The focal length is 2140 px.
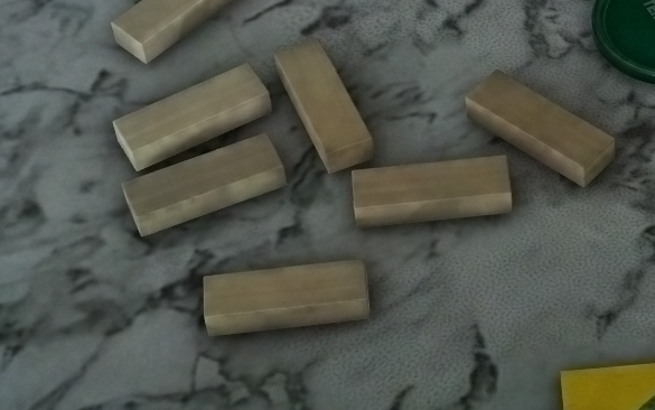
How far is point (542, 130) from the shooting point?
3.425 feet

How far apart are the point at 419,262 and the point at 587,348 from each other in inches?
3.73

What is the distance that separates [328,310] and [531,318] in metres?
0.094

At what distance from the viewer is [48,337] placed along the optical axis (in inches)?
40.01

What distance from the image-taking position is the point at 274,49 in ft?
3.676

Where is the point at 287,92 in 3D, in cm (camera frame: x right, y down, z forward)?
(-2.1, -5.8, 110.0)

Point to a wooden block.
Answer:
[440, 190]

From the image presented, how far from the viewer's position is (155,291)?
1.027m

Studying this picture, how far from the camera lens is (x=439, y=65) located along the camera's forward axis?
110.1 centimetres

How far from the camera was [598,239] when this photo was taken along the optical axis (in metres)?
1.017

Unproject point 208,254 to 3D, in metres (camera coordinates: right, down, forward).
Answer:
(-0.057, 0.024, 1.038)

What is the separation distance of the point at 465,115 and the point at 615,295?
136 millimetres

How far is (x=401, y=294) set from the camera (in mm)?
1010

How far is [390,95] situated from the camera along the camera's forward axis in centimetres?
109.1
